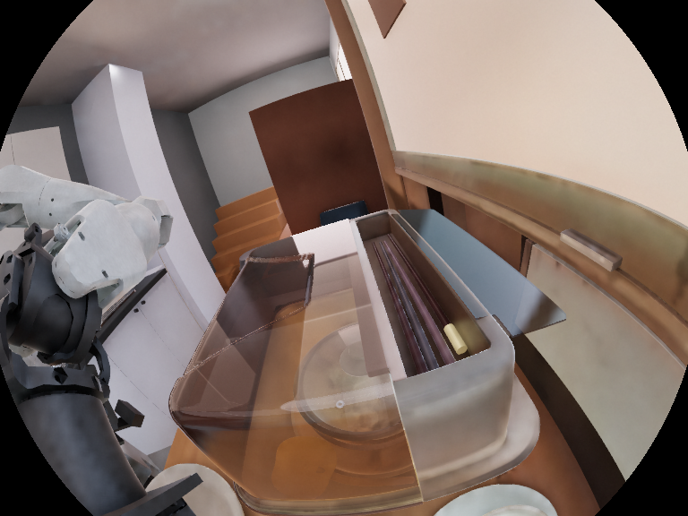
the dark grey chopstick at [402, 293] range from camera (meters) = 0.213
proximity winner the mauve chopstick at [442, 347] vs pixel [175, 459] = mauve chopstick at [442, 347]
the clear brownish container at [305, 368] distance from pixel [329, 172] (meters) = 1.336
